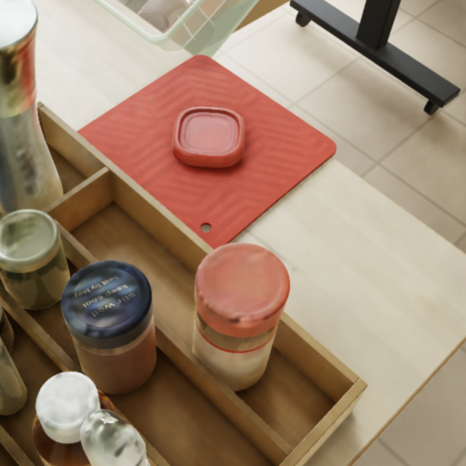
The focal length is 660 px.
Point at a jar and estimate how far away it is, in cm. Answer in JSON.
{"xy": [114, 340], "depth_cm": 39.6}
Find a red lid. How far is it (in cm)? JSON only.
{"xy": [193, 144], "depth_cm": 61.5}
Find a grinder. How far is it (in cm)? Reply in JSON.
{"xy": [38, 179], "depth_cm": 53.0}
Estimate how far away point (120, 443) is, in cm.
30.9
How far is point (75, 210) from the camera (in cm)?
54.6
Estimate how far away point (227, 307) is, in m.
0.39
